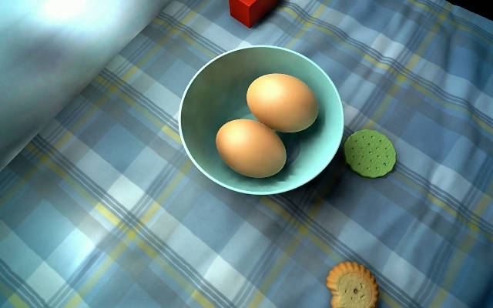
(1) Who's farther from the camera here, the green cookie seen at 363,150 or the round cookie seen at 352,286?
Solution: green cookie
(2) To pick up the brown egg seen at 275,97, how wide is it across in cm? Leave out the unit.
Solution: 5.4
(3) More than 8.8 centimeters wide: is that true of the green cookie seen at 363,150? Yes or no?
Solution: No.
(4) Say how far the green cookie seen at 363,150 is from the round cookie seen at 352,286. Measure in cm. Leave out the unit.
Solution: 11.0
